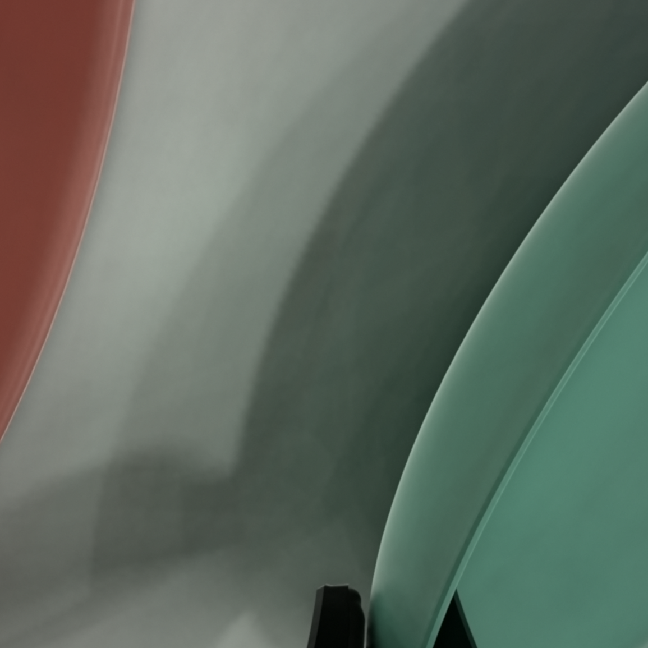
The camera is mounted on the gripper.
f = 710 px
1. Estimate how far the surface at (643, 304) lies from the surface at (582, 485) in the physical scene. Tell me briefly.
It comes to 3.7cm.
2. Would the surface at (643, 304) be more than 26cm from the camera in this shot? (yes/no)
no
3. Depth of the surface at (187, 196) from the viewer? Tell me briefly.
I'd estimate 7.9cm.
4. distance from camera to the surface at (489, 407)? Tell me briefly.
Close to 7.3cm.
